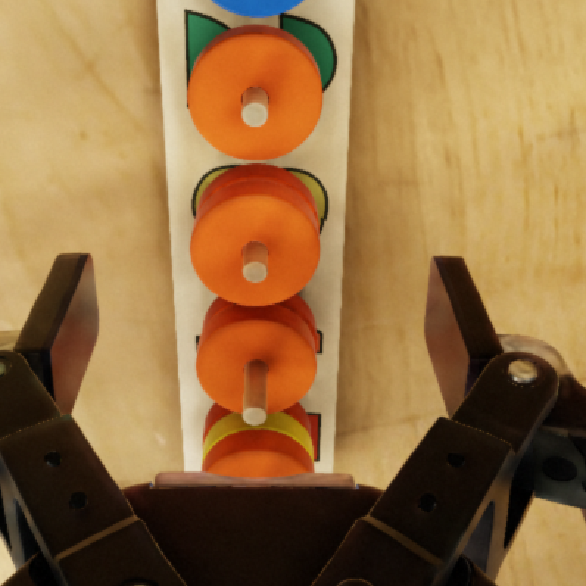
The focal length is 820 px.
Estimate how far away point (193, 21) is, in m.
0.220
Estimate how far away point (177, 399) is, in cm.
29.3
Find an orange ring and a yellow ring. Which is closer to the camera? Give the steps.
Orange ring: at (227, 56), depth ≈ 21.4 cm
Yellow ring: at (276, 420), depth ≈ 26.1 cm
Comparison: 21.4 < 26.1
Answer: orange ring
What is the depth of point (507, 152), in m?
0.251
